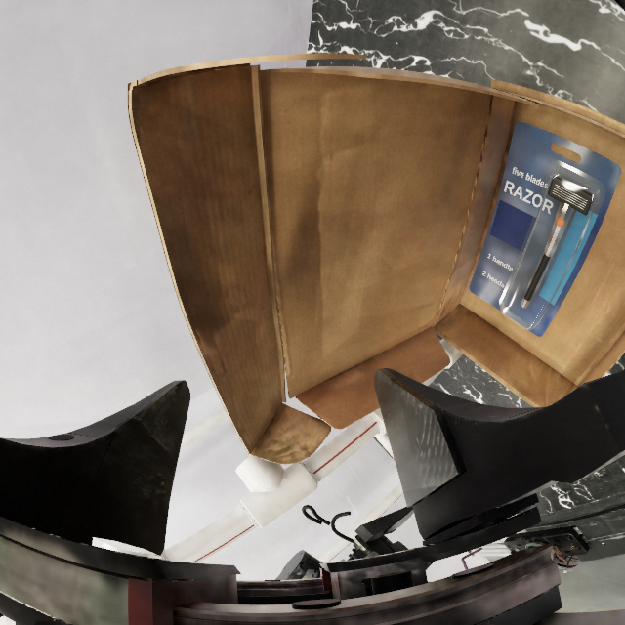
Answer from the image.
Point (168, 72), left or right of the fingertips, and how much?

2.3 cm left

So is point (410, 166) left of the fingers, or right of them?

Right

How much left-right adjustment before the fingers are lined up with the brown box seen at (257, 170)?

0.5 cm left

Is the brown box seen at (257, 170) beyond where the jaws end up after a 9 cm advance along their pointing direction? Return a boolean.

False

